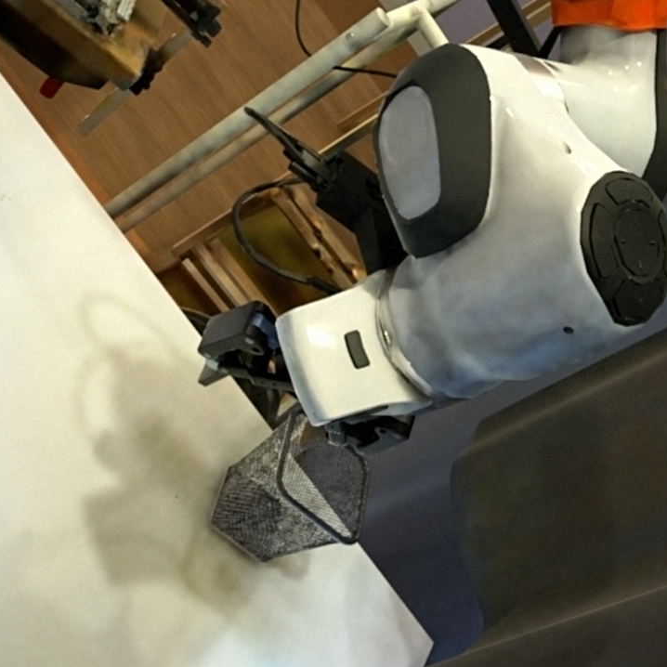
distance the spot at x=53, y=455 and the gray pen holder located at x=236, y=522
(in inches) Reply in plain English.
Straight line: 7.6in.
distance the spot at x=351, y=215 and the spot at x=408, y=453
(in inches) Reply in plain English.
Straight line: 41.7in.
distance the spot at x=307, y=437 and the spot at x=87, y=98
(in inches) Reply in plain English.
Straight line: 65.3in.
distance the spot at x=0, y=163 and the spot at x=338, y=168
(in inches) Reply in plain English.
Straight line: 16.3in.
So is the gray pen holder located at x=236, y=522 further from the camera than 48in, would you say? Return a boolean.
False
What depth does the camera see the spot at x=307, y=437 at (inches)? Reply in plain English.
The spot at x=307, y=437 sits about 28.2in away.
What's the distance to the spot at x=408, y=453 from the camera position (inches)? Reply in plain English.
Roughly 63.6in.
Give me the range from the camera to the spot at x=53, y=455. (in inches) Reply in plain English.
Its depth is about 30.6in.
